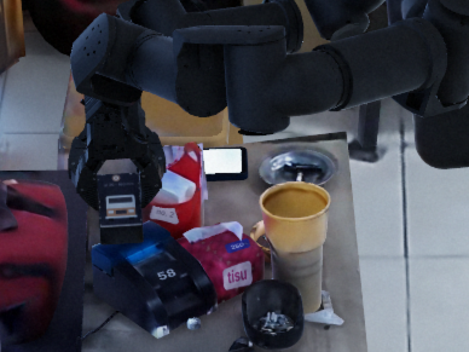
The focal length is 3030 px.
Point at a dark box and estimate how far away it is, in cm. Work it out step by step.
Location: (126, 235)
Edge pixels: (100, 238), (143, 236)
Span in pixels = √((143 - 100)² + (238 - 236)²) = 43 px
Actual span ≈ 6.0 cm
Distance from the camera = focal length · actual span / span in pixels = 3030 · 6.0 / 43 = 422.8 cm
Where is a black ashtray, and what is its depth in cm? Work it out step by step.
Location: (285, 311)
Edge pixels: (241, 315), (304, 315)
Span in pixels = 304 - 241 = 63 px
Actual span ≈ 8.8 cm
Distance from the camera = focal length · actual span / span in pixels = 3030 · 8.8 / 63 = 423.2 cm
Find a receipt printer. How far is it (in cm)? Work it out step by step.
Location: (148, 273)
Edge pixels: (105, 302), (195, 258)
Span in pixels = √((195 - 105)² + (302 - 258)²) = 100 px
Actual span ≈ 14.5 cm
Distance from the camera = focal length · actual span / span in pixels = 3030 · 14.5 / 100 = 439.4 cm
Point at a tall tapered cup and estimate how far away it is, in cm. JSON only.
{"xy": [289, 205], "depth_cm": 423.0}
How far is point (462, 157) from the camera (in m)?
4.134
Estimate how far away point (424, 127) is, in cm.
412.0
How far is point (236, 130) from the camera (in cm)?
553.8
